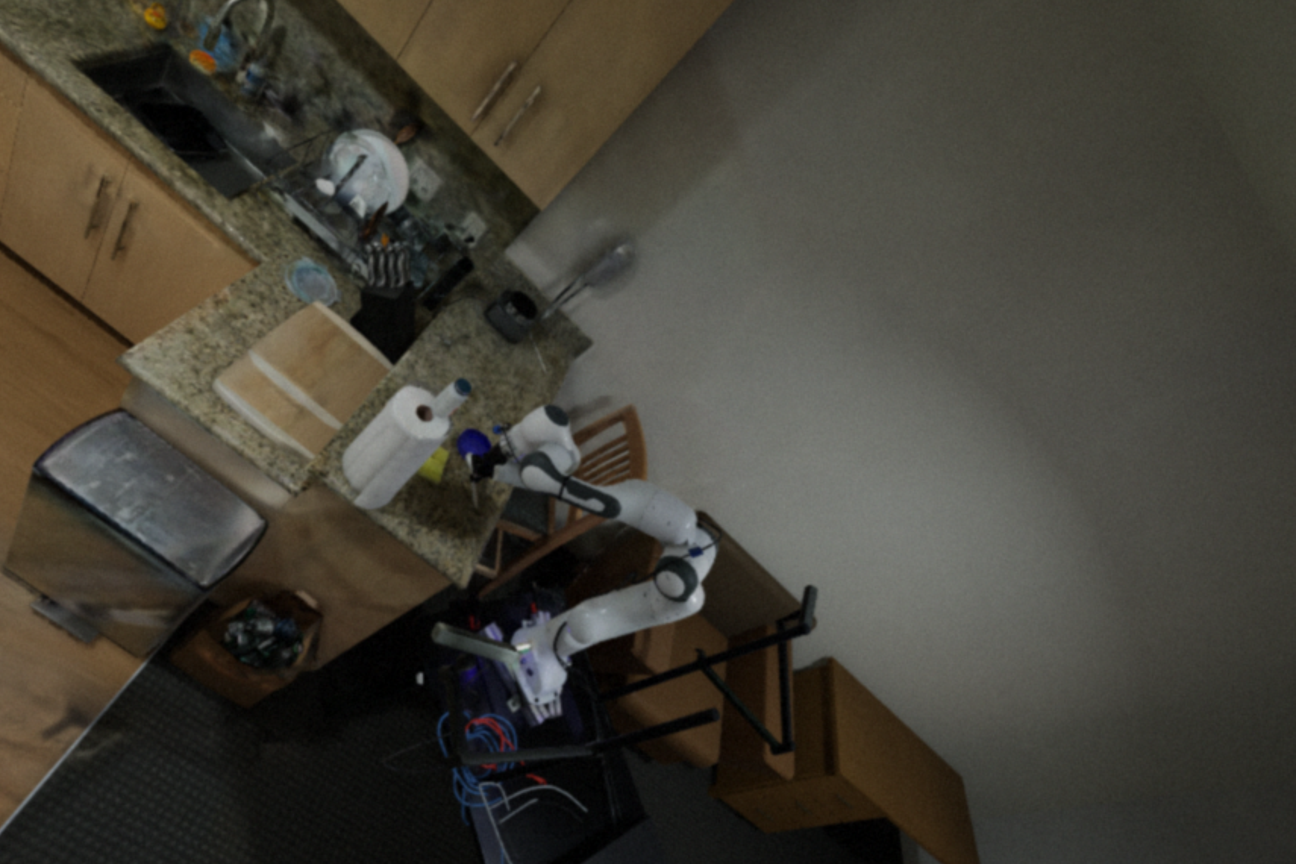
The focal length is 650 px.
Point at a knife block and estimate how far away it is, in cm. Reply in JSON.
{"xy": [391, 323], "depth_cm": 193.6}
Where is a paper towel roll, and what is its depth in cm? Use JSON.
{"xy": [402, 453], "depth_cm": 147.8}
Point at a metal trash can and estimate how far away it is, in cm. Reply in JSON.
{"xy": [82, 522], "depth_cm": 154.4}
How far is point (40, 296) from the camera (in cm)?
226.9
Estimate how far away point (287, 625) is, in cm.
197.7
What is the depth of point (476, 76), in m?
1.752
